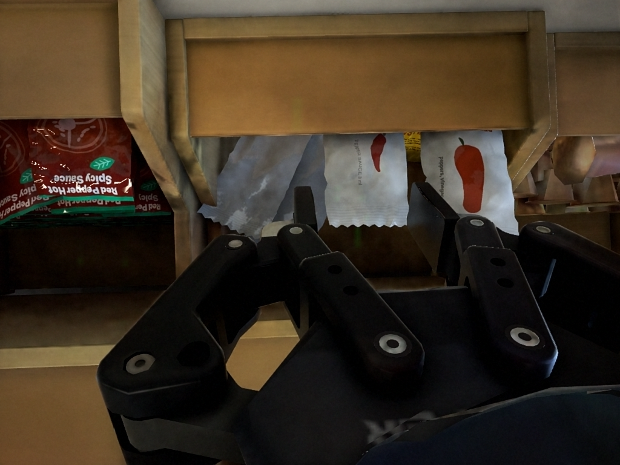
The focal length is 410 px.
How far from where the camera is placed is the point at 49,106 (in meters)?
0.15

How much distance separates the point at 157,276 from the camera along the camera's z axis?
11.86 inches

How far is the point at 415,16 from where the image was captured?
6.92 inches

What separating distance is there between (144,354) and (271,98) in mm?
129

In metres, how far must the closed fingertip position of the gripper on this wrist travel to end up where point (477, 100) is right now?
0.07

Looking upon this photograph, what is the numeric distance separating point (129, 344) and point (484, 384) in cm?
6.9

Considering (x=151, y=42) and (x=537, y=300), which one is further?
(x=151, y=42)

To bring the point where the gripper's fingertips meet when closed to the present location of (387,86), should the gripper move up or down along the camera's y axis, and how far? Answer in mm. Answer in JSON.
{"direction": "up", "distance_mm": 52}

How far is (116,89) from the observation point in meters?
0.15

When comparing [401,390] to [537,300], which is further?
[537,300]

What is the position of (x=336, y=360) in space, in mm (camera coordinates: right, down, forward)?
(5, 26, 82)

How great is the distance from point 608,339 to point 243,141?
0.19 m

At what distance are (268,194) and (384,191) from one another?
0.07 metres

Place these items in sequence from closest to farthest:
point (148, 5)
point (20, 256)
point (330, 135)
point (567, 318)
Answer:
point (567, 318)
point (148, 5)
point (330, 135)
point (20, 256)

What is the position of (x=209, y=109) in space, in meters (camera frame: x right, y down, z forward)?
(-0.044, -0.053, 0.177)

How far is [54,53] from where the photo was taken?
0.15 meters

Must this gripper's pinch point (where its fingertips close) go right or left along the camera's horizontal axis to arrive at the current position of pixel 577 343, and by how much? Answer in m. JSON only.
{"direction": "right", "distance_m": 0.036}

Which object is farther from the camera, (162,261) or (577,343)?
(162,261)

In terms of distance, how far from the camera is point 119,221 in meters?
0.24

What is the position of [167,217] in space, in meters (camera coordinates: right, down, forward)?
(-0.078, -0.008, 0.222)

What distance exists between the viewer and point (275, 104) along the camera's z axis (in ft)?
0.58

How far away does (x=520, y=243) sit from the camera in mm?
127

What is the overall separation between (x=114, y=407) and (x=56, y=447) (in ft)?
0.32

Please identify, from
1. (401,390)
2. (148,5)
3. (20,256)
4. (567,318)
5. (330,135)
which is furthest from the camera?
(20,256)

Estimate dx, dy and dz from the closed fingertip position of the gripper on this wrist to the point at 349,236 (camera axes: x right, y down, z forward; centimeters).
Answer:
(1.1, 1.5, 15.6)

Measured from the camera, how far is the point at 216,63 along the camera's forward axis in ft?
0.58

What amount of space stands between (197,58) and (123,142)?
49 mm
